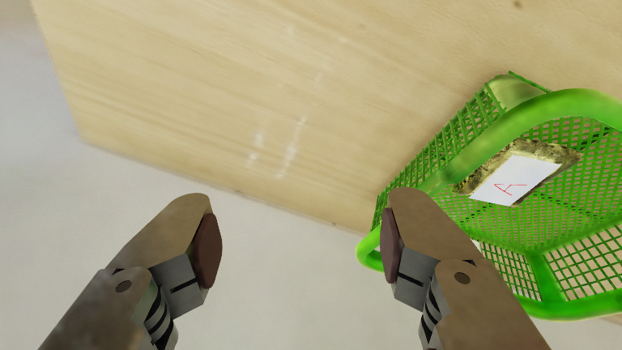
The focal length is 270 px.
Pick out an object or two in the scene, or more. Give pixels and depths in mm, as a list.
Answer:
- green basket [526,112]: 160 mm

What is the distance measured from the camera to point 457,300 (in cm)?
8.6

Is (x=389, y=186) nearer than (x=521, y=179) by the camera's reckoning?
No

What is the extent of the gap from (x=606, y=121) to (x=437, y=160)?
4.48 inches

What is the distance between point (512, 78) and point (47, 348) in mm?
307

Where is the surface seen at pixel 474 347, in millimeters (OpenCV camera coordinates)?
(44, 47, 73)

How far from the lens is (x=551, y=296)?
0.398m

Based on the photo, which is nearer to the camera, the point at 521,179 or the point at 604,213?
the point at 521,179

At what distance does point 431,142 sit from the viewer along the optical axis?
0.290 meters

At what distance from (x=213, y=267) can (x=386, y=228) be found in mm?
87

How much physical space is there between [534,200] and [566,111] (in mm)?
249

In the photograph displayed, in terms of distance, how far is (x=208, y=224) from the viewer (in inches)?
5.12

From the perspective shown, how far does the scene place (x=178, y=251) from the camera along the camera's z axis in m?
0.110

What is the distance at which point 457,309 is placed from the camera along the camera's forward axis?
0.083 m

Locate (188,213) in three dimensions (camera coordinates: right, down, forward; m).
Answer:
(-0.060, 0.019, 0.132)

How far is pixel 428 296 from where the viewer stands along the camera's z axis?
10.2cm

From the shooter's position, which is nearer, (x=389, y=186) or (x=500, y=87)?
(x=500, y=87)

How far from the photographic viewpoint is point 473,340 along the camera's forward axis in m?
0.075
